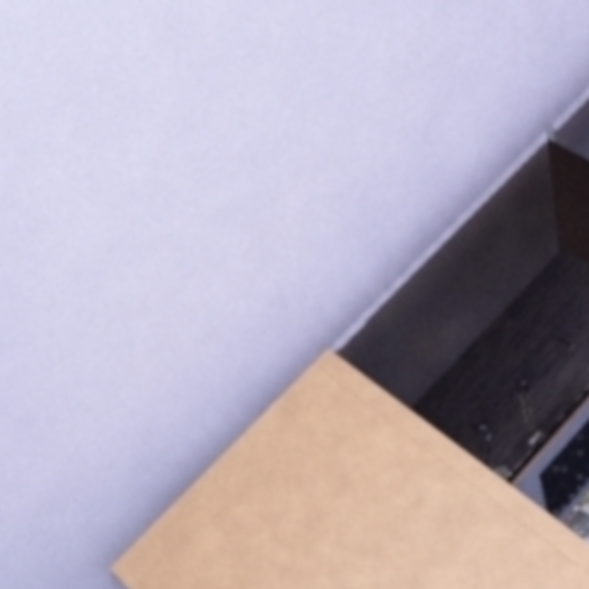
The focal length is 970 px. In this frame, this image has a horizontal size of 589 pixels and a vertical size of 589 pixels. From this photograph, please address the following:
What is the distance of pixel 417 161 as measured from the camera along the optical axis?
3.630 ft

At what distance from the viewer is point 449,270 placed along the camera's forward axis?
3.704 feet

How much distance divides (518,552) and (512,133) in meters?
0.568

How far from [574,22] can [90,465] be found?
2.498ft

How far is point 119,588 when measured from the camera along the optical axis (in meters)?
1.119

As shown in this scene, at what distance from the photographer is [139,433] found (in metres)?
1.011

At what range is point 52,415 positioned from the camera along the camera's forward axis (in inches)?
36.09

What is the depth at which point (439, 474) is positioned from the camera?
917mm

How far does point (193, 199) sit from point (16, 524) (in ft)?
1.181

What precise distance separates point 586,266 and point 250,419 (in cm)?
56.8

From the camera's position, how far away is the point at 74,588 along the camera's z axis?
106.2 centimetres

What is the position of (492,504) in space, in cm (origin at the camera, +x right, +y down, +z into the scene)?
(18.6, 19.7, 88.2)

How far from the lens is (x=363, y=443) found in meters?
0.962

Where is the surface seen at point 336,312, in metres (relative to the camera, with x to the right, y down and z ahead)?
(0.050, 0.022, 1.142)
